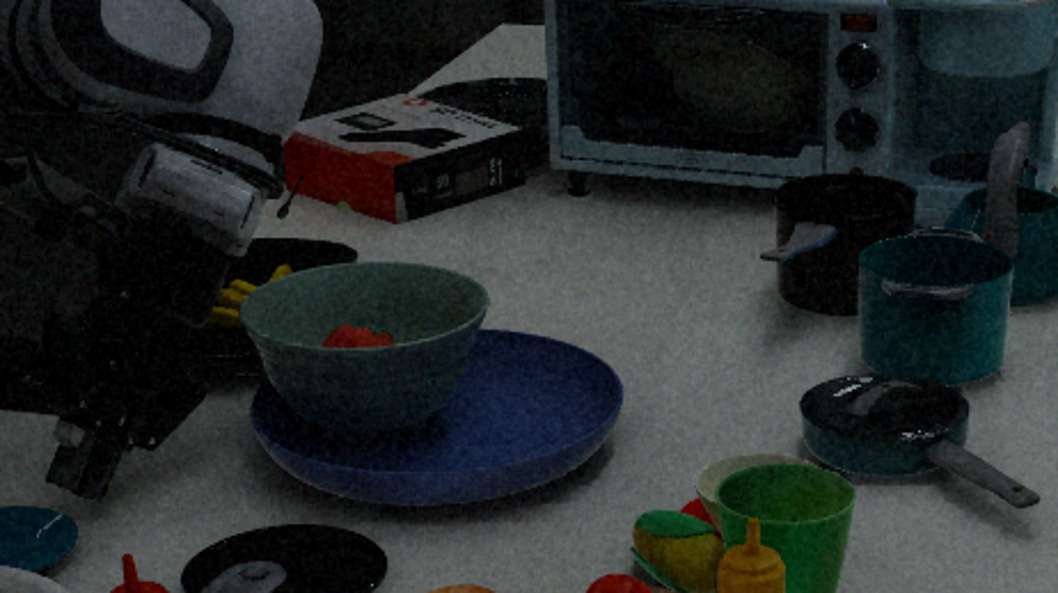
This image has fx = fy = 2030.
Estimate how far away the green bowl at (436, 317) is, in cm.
133.4
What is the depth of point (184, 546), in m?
1.251
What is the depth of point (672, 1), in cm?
177.6
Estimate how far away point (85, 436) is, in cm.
126.0
